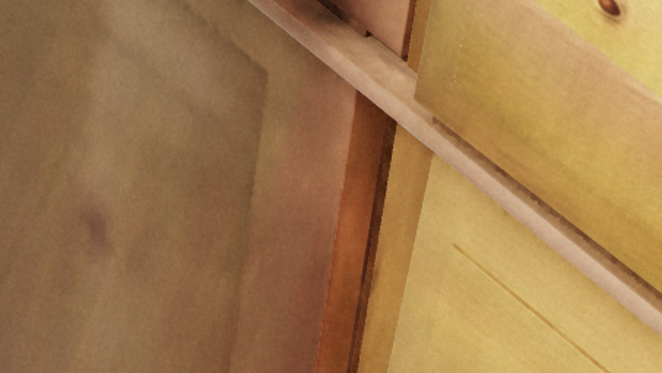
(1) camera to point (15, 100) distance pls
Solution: It's 4.8 feet away.
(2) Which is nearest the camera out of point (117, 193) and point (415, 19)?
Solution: Point (415, 19) is closest.
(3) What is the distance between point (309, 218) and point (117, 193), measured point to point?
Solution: Close to 0.5 feet.
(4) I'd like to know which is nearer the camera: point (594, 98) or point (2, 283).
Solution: Point (594, 98) is closest.
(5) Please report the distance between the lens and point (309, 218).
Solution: Maybe 4.3 feet.
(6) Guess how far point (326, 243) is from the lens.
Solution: Maybe 4.3 feet.
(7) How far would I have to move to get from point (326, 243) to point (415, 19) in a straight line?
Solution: I get 0.4 feet.
